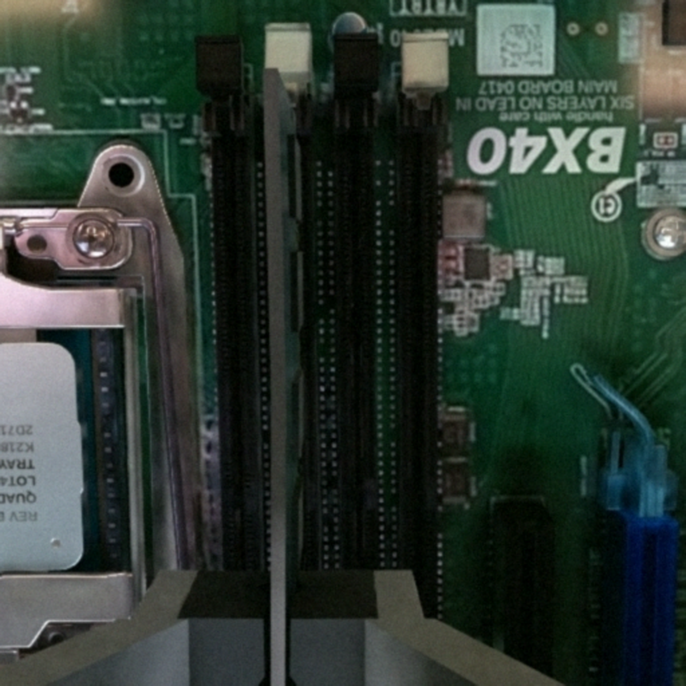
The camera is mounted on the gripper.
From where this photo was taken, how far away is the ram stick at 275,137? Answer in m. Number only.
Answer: 0.082
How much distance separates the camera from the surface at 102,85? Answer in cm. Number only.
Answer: 13.7
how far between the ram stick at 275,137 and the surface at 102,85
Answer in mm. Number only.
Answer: 68
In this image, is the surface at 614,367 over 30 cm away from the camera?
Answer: no
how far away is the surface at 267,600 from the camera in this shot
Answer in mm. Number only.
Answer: 93
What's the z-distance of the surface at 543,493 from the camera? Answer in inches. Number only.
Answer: 5.7
